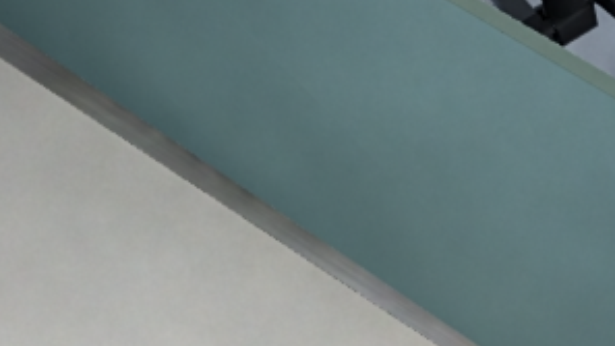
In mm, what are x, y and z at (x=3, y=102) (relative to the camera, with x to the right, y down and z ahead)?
(-357, -83, 2410)

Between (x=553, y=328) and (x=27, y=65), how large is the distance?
0.741 metres

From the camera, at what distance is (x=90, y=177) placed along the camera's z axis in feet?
7.666

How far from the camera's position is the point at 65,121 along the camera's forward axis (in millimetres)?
2395

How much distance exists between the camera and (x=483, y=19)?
1914mm

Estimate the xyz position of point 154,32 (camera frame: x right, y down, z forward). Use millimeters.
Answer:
(-169, -156, 2284)

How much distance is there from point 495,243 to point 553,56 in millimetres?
266

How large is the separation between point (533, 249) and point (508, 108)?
167 millimetres

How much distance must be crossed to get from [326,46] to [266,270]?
11.56 inches

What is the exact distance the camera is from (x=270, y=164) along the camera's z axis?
89.56 inches

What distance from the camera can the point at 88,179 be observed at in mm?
2334

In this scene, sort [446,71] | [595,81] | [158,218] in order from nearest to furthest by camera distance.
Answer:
1. [595,81]
2. [446,71]
3. [158,218]

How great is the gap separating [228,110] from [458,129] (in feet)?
1.124

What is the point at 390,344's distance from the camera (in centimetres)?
219.5

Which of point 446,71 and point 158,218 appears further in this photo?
point 158,218

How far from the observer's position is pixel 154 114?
93.65 inches

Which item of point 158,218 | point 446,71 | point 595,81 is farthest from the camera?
point 158,218

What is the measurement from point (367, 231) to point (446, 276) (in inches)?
4.16

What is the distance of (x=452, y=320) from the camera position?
2.205 m

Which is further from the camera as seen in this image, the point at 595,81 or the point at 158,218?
the point at 158,218

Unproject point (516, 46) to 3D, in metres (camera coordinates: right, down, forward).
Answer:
(0.190, -0.115, 1.900)

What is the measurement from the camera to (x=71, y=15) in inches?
93.73
